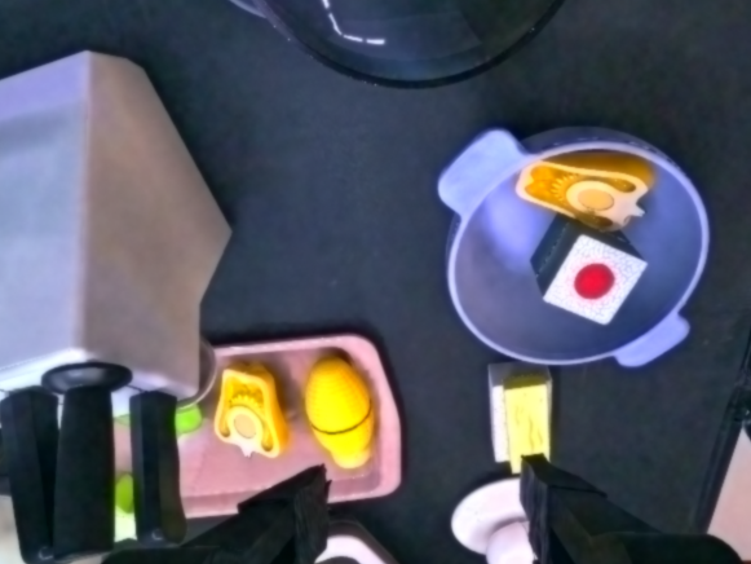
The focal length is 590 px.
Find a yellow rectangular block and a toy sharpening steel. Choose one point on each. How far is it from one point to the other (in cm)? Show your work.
Yellow rectangular block: pixel (518, 402), depth ≈ 35.1 cm
Toy sharpening steel: pixel (82, 404), depth ≈ 18.2 cm
Gap across the image ≈ 15.9 cm
Depth gap = 35.1 − 18.2 = 16.9 cm
Distance = √(gap across the image² + depth gap²) = √(15.9² + 16.9²) = 23.2 cm
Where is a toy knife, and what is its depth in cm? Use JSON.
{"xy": [167, 527], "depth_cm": 20.3}
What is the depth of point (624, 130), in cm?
29.2
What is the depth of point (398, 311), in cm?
34.6
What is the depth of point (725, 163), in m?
0.306
